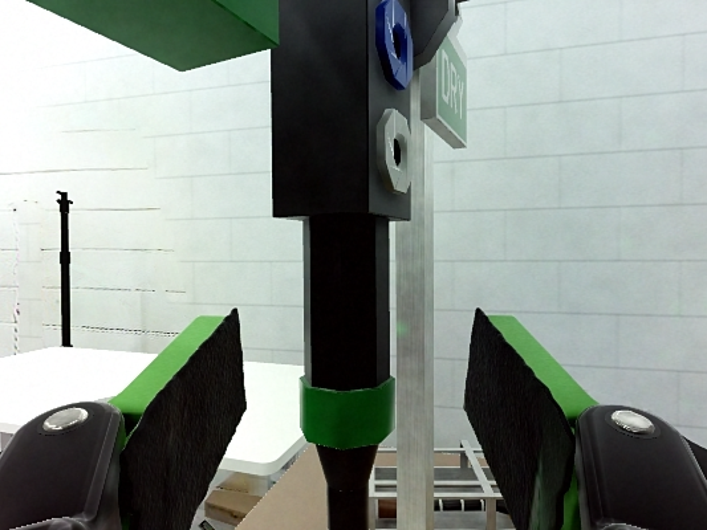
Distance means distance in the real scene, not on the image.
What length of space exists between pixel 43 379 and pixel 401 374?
144.0 centimetres

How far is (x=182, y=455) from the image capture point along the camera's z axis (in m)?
0.066

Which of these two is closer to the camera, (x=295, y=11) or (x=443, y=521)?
(x=295, y=11)

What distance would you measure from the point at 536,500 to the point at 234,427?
0.060 m

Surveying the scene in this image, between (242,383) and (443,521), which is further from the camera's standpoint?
(443,521)

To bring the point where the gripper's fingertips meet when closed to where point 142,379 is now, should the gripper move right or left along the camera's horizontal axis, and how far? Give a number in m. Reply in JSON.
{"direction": "left", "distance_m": 0.034}

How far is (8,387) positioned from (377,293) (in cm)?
153.1

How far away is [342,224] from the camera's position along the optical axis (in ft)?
0.376

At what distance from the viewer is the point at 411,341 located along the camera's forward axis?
27.7cm

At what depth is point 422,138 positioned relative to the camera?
0.270m

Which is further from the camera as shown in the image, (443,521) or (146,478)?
(443,521)

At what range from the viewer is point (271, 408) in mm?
1038

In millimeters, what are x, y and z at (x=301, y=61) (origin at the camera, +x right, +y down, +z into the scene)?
(-14, -54, 114)

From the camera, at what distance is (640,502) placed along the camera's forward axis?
39 mm

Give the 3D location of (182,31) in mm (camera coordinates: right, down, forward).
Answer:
(-27, -38, 69)

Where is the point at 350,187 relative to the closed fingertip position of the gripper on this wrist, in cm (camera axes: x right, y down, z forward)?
(-0.1, -4.1, 0.7)

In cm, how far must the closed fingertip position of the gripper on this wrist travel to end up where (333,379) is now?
2.0

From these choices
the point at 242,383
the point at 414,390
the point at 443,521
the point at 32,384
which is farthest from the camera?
the point at 32,384

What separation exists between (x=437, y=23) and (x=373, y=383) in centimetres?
10.9

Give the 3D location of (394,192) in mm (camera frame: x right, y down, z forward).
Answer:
(12, -20, 120)

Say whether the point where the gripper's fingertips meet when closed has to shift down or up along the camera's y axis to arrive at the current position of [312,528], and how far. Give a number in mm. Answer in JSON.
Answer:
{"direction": "down", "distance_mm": 292}

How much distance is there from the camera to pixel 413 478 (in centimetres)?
28.0

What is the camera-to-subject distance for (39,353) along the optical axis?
1667 millimetres

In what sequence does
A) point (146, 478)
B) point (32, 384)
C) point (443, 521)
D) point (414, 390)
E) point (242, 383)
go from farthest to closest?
point (32, 384) > point (443, 521) > point (414, 390) > point (242, 383) > point (146, 478)

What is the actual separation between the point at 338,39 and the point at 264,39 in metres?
0.043

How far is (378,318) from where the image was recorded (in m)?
0.120
